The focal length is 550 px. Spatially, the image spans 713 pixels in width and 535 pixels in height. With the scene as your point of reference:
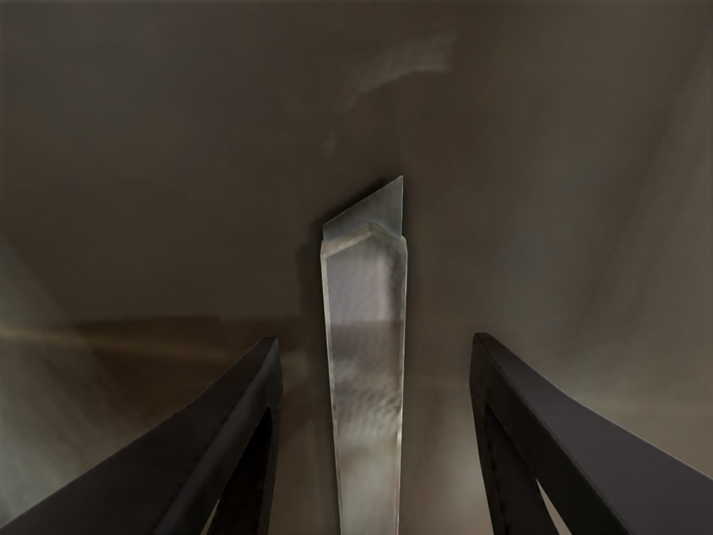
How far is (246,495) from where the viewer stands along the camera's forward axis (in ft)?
0.324

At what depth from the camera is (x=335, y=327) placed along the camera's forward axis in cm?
12.7

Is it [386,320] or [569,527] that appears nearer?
[569,527]

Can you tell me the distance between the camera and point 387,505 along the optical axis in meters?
0.167

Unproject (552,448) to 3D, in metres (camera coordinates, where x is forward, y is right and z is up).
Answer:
(0.071, 0.025, -0.023)

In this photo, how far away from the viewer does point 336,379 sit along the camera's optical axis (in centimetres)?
13.6

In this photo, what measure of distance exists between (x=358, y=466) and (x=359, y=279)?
65mm

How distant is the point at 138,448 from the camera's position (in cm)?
7.0

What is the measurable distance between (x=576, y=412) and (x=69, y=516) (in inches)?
2.48

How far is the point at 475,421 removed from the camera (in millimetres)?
113

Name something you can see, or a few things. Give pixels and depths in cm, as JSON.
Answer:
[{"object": "silver utility knife", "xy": [360, 411], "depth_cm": 14.3}]

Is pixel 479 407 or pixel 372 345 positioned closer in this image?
pixel 479 407

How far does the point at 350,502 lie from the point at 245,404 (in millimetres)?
94

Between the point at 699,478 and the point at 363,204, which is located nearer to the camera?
the point at 699,478

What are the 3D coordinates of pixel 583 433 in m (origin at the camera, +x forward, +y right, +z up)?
(0.070, 0.029, -0.021)

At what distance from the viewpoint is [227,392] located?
0.282 feet

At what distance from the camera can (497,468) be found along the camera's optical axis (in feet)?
0.329
